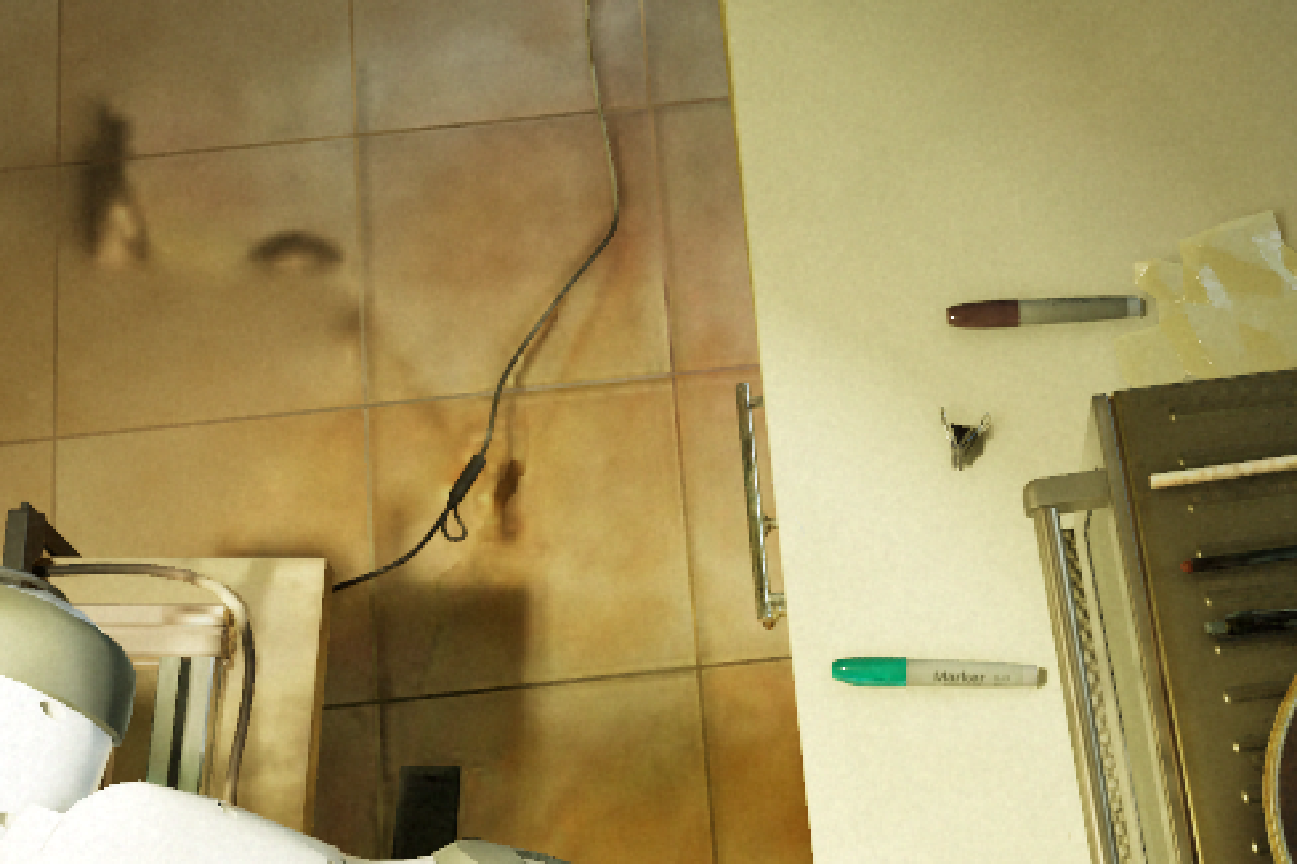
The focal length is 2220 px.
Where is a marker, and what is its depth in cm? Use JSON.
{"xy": [976, 317], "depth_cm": 156.9}
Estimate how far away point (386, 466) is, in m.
2.553
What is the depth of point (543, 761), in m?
2.440
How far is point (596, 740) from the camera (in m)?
2.447
